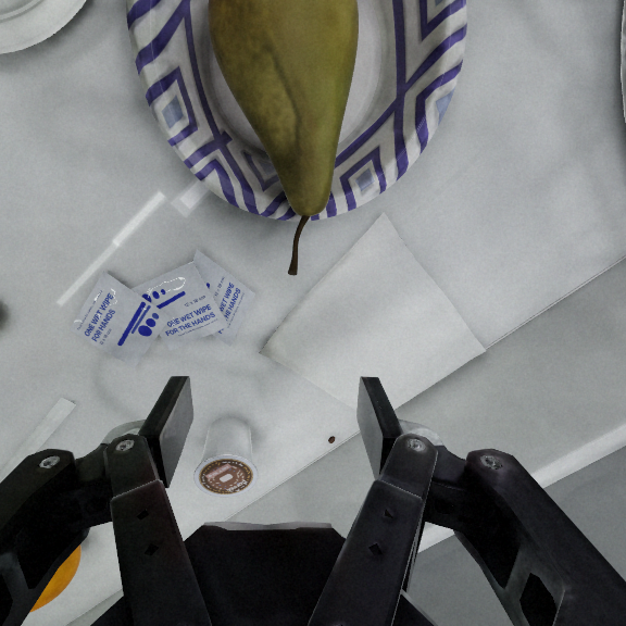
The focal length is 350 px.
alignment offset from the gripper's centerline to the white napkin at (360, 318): right: 6.2 cm, then down: 1.4 cm
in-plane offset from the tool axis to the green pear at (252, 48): left: 0.8 cm, then up: 13.4 cm
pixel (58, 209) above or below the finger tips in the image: above
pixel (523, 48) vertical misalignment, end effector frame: up: 15.5 cm
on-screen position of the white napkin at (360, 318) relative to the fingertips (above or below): above
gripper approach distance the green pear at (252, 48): 3.0 cm
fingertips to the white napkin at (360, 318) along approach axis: 11.9 cm
